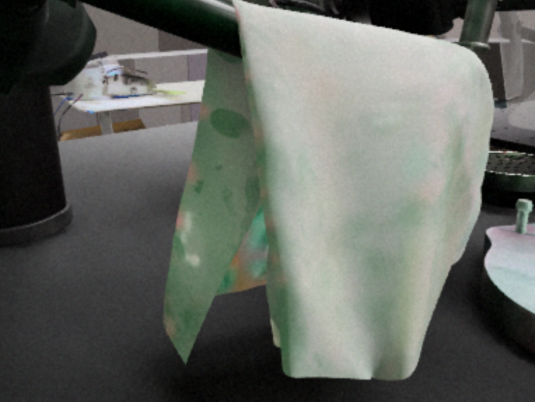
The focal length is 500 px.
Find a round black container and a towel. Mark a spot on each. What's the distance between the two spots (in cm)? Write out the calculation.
Round black container: at (495, 191), depth ≈ 48.1 cm
Towel: at (353, 198), depth ≈ 20.8 cm
Difference in the image plane ≈ 20.5 cm
Depth difference = 48.1 − 20.8 = 27.3 cm
Distance = √(difference in the image plane² + depth difference²) = √(20.5² + 27.3²) = 34.1 cm
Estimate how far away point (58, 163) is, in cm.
46.4
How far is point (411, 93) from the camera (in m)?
0.208
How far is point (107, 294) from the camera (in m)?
0.353
